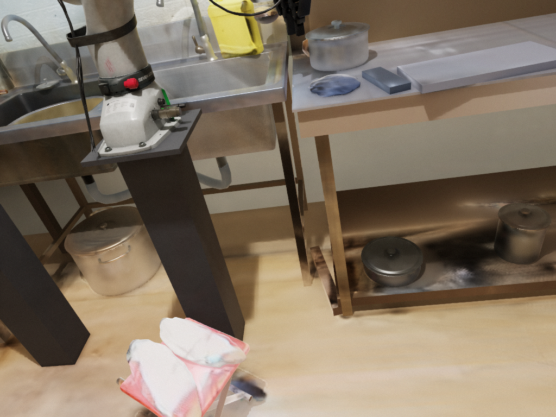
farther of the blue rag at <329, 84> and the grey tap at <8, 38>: grey tap
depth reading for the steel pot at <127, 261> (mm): 1591
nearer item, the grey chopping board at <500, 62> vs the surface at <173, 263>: grey chopping board at <500, 62>
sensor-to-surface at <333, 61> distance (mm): 1048
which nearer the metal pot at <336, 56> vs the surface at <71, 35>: surface at <71, 35>
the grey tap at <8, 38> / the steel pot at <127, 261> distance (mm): 888
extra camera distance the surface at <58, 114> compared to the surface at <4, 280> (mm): 424
